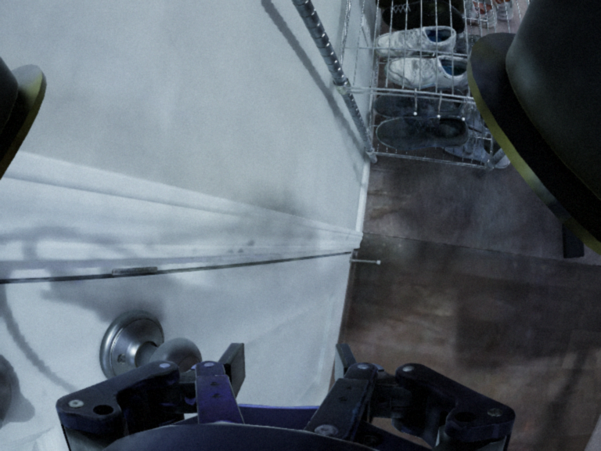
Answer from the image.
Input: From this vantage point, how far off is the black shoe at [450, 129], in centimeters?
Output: approx. 82.7 centimeters
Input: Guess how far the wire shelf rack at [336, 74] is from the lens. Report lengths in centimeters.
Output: approx. 49.1 centimeters
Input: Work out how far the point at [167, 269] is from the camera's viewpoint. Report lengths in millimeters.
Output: approx. 252 millimeters
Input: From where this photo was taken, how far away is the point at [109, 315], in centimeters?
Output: approx. 19.2 centimeters
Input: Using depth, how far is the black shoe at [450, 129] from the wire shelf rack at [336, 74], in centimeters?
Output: approx. 51.2 centimeters
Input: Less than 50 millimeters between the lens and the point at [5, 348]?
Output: no
